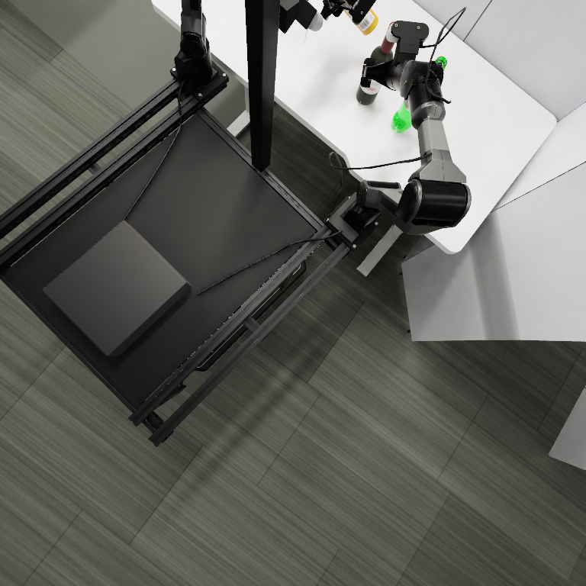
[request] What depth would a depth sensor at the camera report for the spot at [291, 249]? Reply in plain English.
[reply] I'd estimate 98 centimetres.
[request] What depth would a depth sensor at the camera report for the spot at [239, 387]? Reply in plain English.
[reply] I'd estimate 161 centimetres.
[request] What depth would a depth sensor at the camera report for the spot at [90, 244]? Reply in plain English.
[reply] I'd estimate 93 centimetres.
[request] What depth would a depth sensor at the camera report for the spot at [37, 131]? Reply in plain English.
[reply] I'd estimate 170 centimetres.
